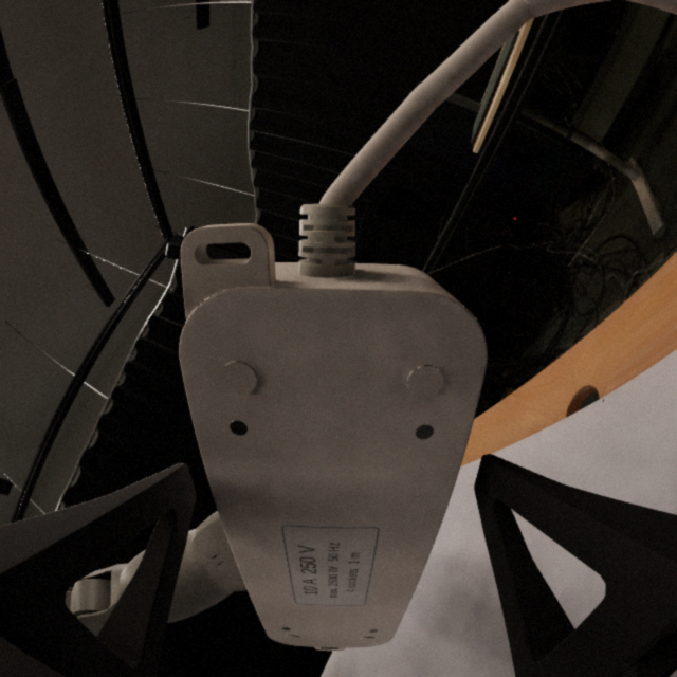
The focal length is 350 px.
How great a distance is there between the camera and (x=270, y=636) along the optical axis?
0.14 metres

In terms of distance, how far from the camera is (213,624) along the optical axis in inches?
49.07

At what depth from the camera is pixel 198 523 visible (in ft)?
4.96

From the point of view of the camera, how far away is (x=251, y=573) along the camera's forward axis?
0.351ft

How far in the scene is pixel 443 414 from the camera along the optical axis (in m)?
0.08

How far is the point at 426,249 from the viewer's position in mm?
1478

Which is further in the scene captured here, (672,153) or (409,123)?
(672,153)

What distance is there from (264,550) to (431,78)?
13.9cm

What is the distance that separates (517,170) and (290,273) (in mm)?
1967

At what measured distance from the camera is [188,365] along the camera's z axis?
0.237 ft

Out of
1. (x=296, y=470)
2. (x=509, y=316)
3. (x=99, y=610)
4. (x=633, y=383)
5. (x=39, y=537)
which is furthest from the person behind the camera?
(x=509, y=316)

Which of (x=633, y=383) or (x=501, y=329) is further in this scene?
(x=501, y=329)

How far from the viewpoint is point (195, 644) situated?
1.17 m

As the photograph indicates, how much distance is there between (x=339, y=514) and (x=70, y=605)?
60.2 cm

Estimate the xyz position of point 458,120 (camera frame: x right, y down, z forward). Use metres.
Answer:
(0.572, -1.041, 1.370)

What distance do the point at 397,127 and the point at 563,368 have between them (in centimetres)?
35.6

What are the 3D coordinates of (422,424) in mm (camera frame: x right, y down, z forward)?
(20, 20, 78)

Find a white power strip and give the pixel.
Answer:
(279, 378)
